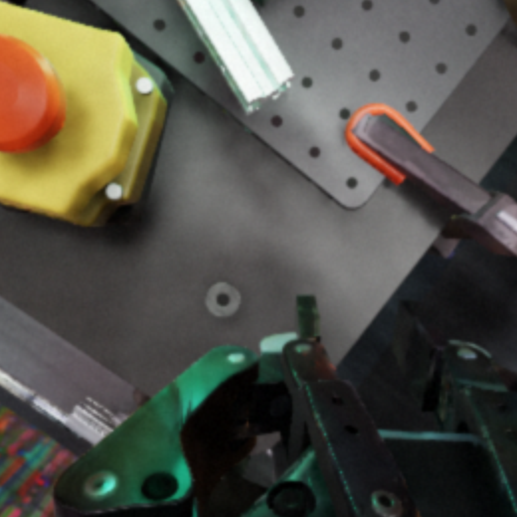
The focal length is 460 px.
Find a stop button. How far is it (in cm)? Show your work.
Pixel: (46, 152)
Opposite edges: (20, 212), (71, 22)
Apparent size = sqrt((71 - 20)^2 + (212 - 22)^2) = 197 px
Real size ≈ 8.1 cm
Distance from the camera = focal length * real size / apparent size = 460 * 8.1 / 197 = 18.9 cm
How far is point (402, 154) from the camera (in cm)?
22.5
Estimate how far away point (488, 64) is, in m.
0.26
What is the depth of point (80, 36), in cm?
18.7
